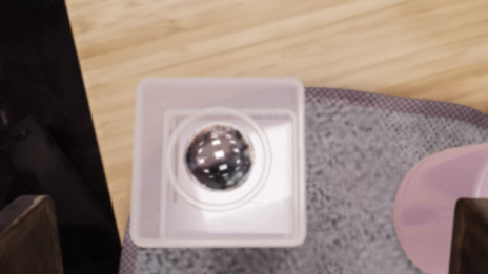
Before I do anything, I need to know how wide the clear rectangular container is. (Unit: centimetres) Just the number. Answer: 4.4
